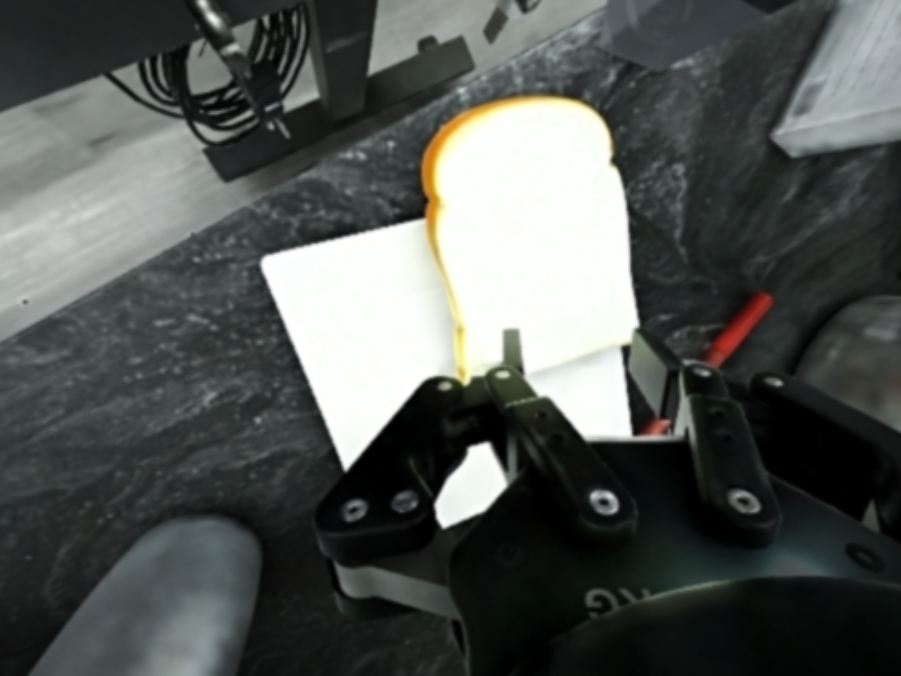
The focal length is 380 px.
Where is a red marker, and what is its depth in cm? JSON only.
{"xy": [725, 338], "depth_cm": 28.3}
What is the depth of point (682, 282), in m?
0.27
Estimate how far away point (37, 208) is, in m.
0.80
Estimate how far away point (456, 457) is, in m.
0.12
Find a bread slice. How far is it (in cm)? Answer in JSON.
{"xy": [533, 248], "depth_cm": 18.8}
